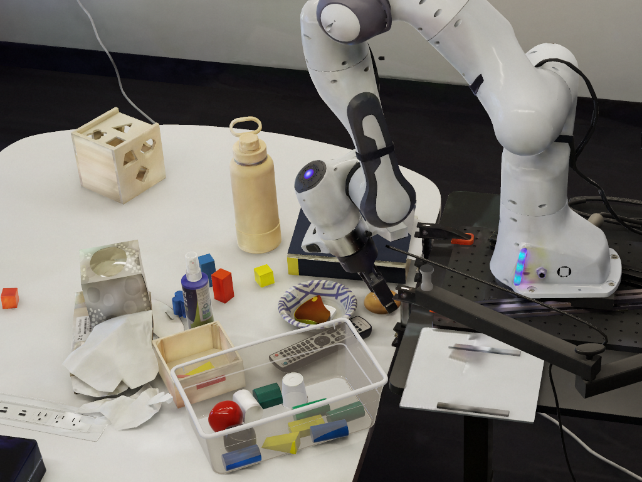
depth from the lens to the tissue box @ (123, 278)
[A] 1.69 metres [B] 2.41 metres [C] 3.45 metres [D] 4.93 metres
[B] 2.41 metres
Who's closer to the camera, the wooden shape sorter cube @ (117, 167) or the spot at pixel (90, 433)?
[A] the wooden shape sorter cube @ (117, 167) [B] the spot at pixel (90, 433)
[B] the spot at pixel (90, 433)
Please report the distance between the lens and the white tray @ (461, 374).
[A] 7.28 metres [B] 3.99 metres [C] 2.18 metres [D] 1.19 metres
[C] 2.18 metres
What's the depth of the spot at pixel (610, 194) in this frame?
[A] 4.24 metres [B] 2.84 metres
[A] 4.24 metres
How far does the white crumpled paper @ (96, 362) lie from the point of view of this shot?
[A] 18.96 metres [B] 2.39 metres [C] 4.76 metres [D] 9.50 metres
[B] 2.39 metres
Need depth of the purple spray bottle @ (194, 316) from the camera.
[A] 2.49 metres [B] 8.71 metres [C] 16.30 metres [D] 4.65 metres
[A] 2.49 metres
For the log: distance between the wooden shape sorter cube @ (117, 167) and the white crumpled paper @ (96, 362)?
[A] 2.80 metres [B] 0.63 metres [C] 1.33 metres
[B] 0.63 metres
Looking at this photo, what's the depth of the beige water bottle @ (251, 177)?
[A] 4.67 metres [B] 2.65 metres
[B] 2.65 metres
